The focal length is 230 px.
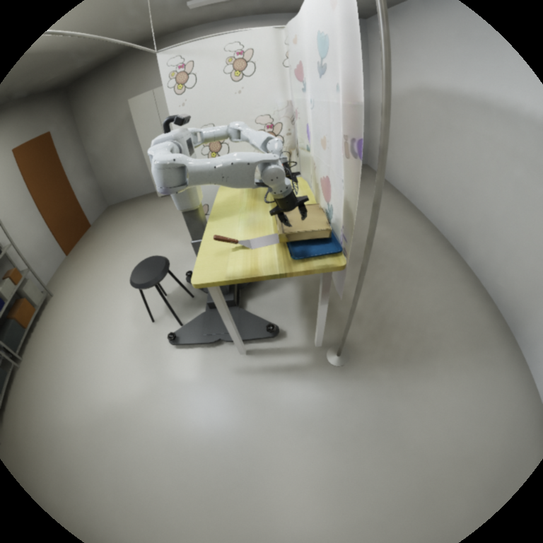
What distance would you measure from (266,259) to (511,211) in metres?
1.995

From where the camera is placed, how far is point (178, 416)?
3.646 feet

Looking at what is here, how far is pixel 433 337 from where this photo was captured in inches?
50.28

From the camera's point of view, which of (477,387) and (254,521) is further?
(477,387)

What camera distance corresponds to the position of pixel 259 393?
120.4 centimetres

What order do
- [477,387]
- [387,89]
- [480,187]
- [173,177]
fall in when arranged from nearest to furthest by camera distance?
[387,89] → [173,177] → [477,387] → [480,187]

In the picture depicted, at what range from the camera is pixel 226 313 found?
1074 millimetres

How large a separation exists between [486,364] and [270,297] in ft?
5.808

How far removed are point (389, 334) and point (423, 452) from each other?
82.5 cm

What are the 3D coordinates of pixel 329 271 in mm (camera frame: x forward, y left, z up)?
(859, -225, 1)

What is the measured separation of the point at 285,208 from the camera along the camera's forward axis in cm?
76.3

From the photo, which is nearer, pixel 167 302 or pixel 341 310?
pixel 167 302

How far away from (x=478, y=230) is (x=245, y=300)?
224.3 centimetres

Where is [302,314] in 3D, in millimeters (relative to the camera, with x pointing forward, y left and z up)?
(1579, -218, -308)

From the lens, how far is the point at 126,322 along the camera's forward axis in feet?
5.450

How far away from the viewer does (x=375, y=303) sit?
1564 millimetres

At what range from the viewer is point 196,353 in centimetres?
142.8
